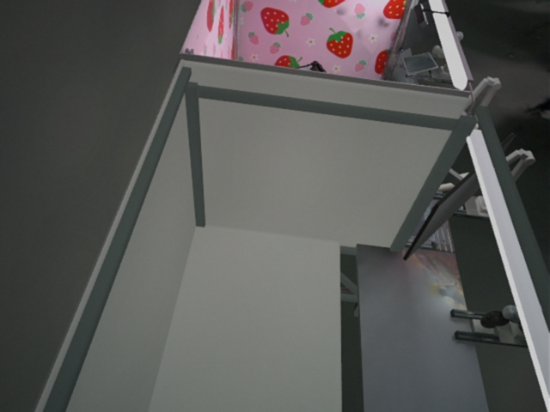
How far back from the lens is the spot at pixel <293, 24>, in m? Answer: 2.65
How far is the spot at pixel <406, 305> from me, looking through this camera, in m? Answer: 2.01
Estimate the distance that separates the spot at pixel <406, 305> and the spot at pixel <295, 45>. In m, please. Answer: 1.74
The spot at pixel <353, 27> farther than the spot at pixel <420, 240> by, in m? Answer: 1.07
